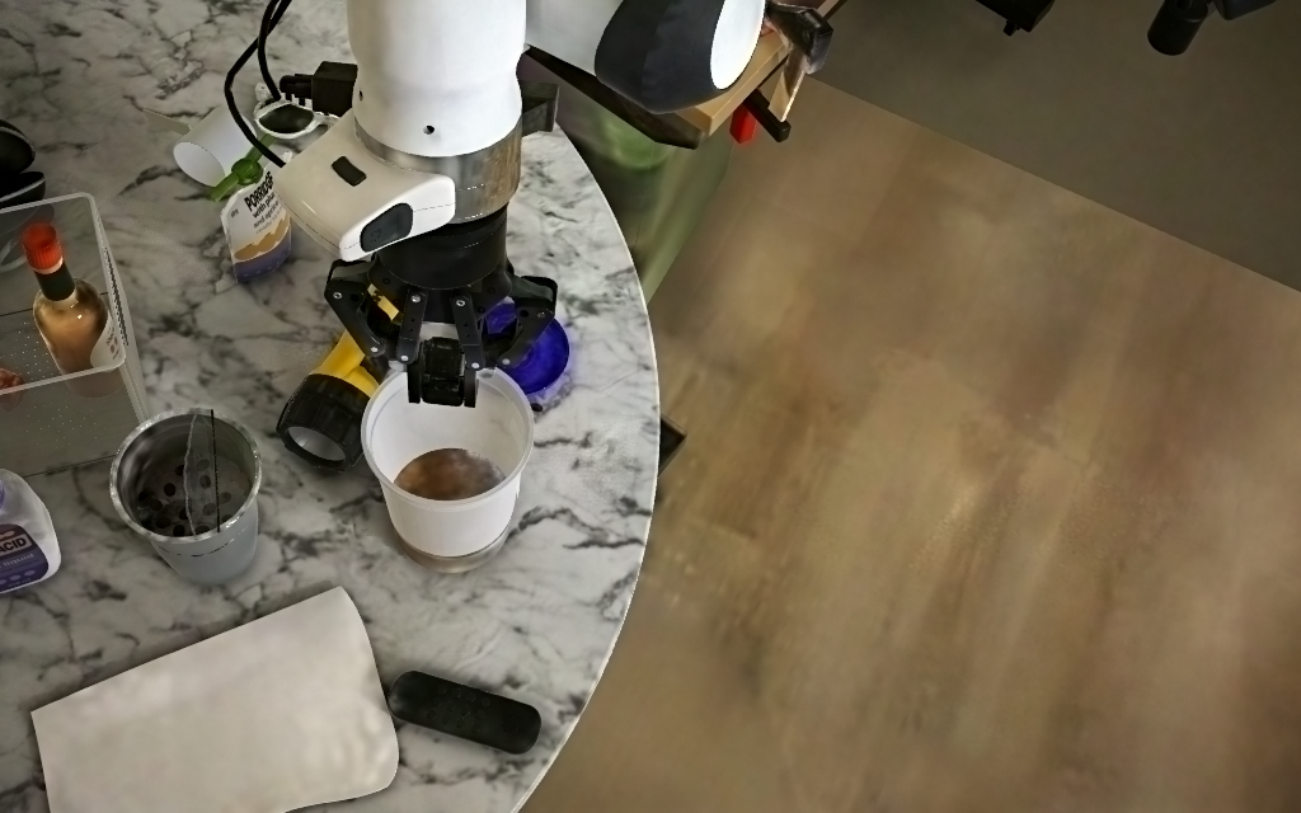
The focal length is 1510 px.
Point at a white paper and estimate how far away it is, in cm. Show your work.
Position in the image: (244, 729)
Edges: (47, 792), (379, 681)
Apparent size = √((379 − 47)² + (792 − 681)²) = 350 px
Physical size ≈ 22.7 cm
Distance from the camera = focal length × physical size / apparent size = 1510 × 22.7 / 350 = 97.9 cm
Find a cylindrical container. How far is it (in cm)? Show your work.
Position in the image: (220, 456)
Edges: (136, 428), (255, 543)
Apparent size = √((255 − 136)² + (543 − 428)²) = 165 px
Physical size ≈ 11.8 cm
Distance from the camera = focal length × physical size / apparent size = 1510 × 11.8 / 165 = 108.0 cm
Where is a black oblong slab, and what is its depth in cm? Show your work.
Position in the image: (446, 713)
Edges: (390, 689), (539, 735)
Apparent size = √((539 − 390)² + (735 − 689)²) = 156 px
Physical size ≈ 10.9 cm
Distance from the camera = focal length × physical size / apparent size = 1510 × 10.9 / 156 = 105.5 cm
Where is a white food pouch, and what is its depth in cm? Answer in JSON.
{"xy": [253, 217], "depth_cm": 115.2}
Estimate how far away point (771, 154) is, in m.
2.25
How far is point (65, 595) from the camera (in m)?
1.07
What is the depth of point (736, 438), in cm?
201.6
